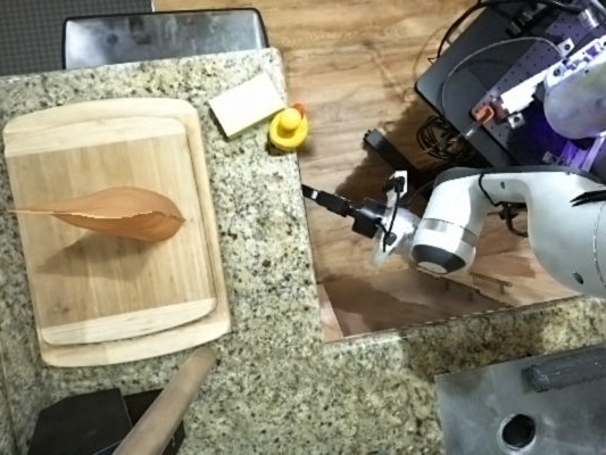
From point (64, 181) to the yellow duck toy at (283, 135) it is 0.366m.
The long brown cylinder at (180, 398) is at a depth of 0.410m.
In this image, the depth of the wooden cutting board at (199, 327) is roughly 0.551m.
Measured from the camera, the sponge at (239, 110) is 0.542m away.
